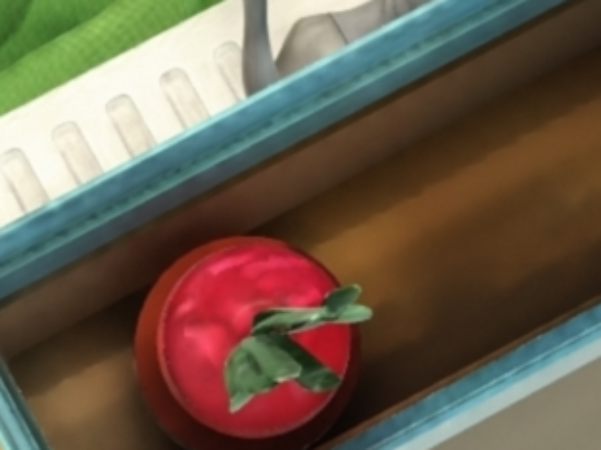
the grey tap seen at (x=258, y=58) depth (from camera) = 111.3 cm
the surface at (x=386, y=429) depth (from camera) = 99.1 cm
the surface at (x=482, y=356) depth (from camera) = 104.8 cm
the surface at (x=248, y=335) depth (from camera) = 97.7 cm
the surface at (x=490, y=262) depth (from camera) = 105.4 cm
